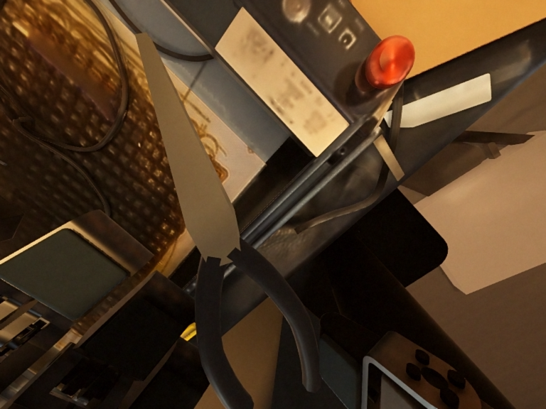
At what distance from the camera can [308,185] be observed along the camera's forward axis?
0.13m

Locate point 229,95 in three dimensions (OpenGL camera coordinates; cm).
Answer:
(-4.4, 11.3, -17.3)

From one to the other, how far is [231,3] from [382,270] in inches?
19.28

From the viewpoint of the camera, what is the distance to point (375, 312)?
29.3 cm

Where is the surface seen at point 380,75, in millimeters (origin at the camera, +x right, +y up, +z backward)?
(57, 68, -88)

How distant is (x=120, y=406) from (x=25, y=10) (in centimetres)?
34.8

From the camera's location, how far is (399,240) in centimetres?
60.3

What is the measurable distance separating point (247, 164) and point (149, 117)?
0.12m

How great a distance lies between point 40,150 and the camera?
204 mm

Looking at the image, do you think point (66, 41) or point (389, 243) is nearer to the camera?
point (66, 41)

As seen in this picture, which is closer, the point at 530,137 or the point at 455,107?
the point at 455,107

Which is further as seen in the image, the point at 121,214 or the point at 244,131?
the point at 121,214

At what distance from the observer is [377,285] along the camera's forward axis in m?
0.34

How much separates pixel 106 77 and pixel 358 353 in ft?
1.00

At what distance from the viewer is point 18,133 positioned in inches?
7.89

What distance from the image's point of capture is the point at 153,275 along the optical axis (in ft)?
0.22

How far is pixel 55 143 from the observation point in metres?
0.20

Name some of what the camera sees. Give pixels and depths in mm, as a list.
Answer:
- long thin cable (2,106): 183 mm
- grey handled pliers (219,245): 59 mm
- white flat strip (444,107): 159 mm
